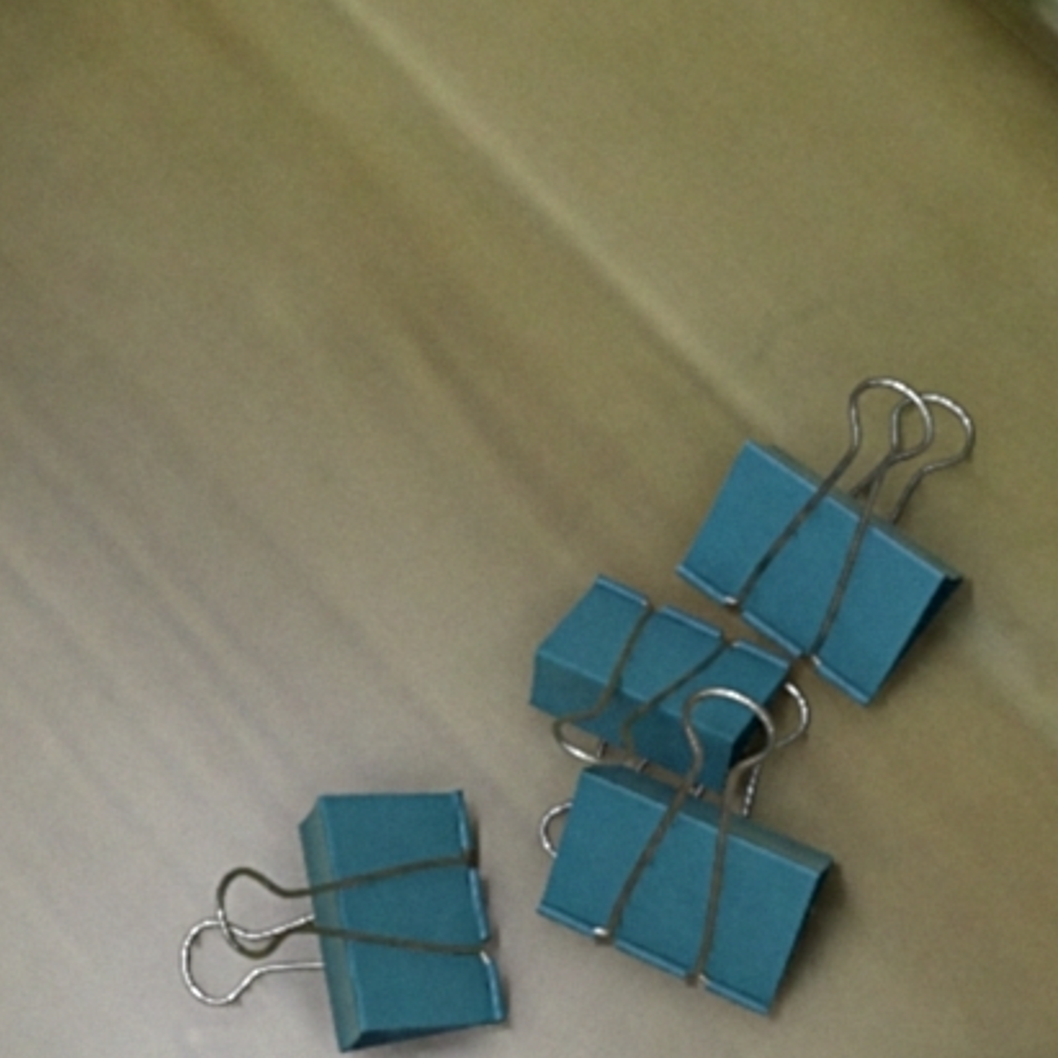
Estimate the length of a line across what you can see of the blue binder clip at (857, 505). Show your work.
Actual span ≈ 5.6 cm
Edge pixels: (764, 638), (937, 393)
Apparent span = √((937 − 764)² + (638 − 393)²) = 300 px
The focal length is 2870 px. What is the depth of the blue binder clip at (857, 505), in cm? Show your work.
Distance = focal length × actual span / apparent span = 2870 × 5.6 / 300 = 53.6 cm
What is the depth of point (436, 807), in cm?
53.2
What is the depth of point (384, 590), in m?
0.549
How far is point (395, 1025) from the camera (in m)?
0.514
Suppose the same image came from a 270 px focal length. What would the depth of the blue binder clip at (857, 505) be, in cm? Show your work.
Distance = focal length × actual span / apparent span = 270 × 5.6 / 300 = 5.0 cm
